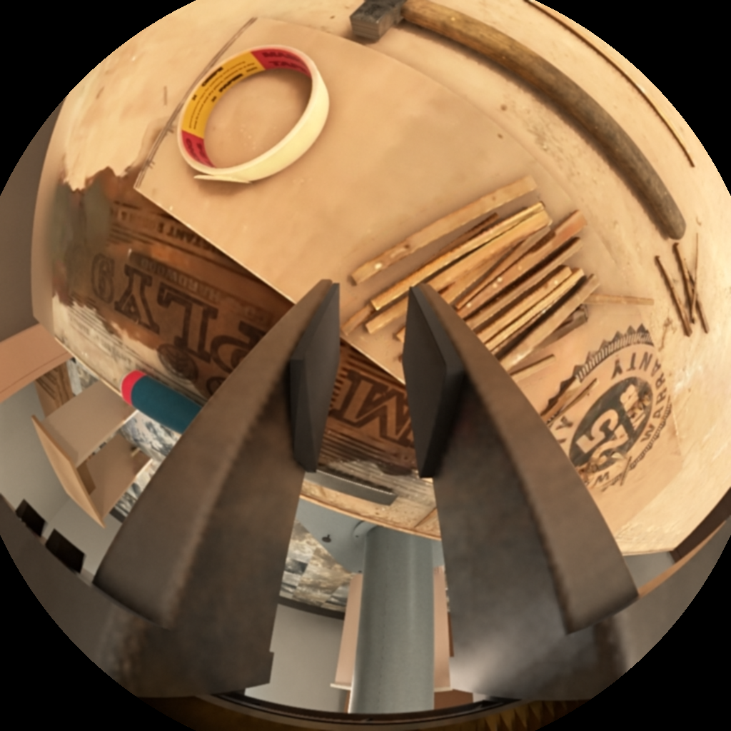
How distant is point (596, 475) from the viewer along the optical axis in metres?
0.192

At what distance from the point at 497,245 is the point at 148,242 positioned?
24.7 cm

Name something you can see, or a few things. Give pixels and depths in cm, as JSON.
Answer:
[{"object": "masking tape roll", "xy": [199, 114], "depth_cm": 9.7}, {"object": "wooden stick", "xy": [567, 393], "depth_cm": 15.6}]

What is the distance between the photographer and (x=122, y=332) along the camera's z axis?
195mm

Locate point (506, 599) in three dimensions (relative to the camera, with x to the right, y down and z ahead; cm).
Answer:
(1.4, 2.3, 1.8)

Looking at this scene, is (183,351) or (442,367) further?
(183,351)

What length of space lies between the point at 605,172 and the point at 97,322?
18.51 inches

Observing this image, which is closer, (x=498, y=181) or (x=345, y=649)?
(x=498, y=181)

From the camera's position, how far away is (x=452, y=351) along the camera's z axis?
0.151 ft

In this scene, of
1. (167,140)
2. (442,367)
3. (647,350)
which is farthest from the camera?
(647,350)

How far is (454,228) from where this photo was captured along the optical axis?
0.124m

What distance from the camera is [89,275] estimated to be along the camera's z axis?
0.566ft

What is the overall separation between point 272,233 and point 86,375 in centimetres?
181.2

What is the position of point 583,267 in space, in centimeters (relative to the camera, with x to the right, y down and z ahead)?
(13.4, -6.0, 12.6)

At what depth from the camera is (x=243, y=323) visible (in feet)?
0.595

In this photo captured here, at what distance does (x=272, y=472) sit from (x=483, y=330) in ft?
0.453

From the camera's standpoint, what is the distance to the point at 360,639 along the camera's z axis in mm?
368

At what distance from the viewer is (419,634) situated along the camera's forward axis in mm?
351
